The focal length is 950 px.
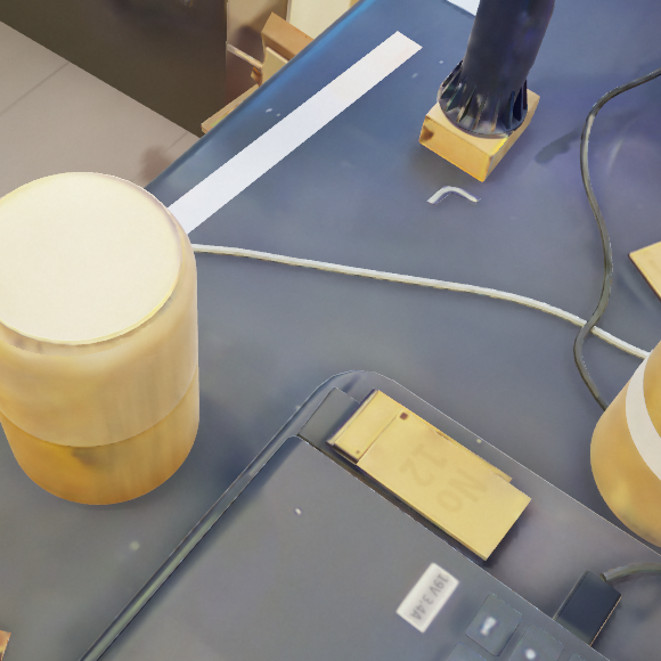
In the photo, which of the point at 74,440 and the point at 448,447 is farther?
the point at 448,447

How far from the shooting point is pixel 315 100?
560mm

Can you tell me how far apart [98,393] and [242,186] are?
0.219 m

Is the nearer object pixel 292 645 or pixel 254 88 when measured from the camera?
pixel 292 645

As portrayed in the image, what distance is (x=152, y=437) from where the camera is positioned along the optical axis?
1.231 feet

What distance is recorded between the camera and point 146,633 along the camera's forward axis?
0.357 meters

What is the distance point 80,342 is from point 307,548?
0.132 meters

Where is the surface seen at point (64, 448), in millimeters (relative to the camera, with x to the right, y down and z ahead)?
(-103, 45, 362)

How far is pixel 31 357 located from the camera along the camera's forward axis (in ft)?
1.020

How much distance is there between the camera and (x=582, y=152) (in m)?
0.540

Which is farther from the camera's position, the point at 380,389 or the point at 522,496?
the point at 380,389

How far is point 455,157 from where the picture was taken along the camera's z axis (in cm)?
54.1

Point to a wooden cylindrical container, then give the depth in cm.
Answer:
(63, 472), 38.3 cm

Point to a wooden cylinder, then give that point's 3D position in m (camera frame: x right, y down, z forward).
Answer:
(68, 238), at (-0.091, -0.032, 0.329)

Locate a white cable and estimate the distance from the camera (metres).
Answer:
(536,304), 0.497 metres

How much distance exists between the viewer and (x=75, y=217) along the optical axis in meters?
0.335

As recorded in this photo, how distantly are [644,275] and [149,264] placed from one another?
0.979 ft

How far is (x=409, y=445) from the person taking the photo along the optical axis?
412 mm

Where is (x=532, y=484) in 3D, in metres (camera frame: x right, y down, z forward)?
(0.090, 0.069, 0.425)

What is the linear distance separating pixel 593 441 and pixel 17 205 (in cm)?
27.9
